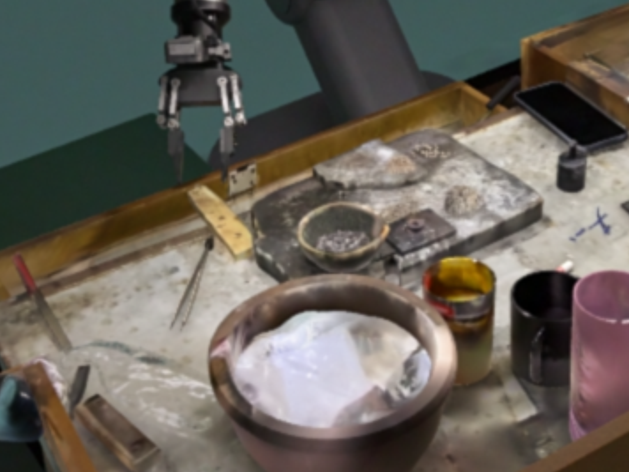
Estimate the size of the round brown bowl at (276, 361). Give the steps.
Physical span ≈ 22.9 cm
Edge pixels: (255, 295), (419, 459)
Apparent span = √((419 − 255)² + (459 − 295)²) = 232 px
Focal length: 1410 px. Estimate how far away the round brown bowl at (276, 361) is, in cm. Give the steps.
Depth = focal length × physical span ÷ apparent span = 1410 × 22.9 ÷ 232 = 139.2 cm
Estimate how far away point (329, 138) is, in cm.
191.9
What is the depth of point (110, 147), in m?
2.393
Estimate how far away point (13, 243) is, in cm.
218.9
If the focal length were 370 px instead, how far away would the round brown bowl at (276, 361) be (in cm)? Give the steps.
Depth = focal length × physical span ÷ apparent span = 370 × 22.9 ÷ 232 = 36.5 cm
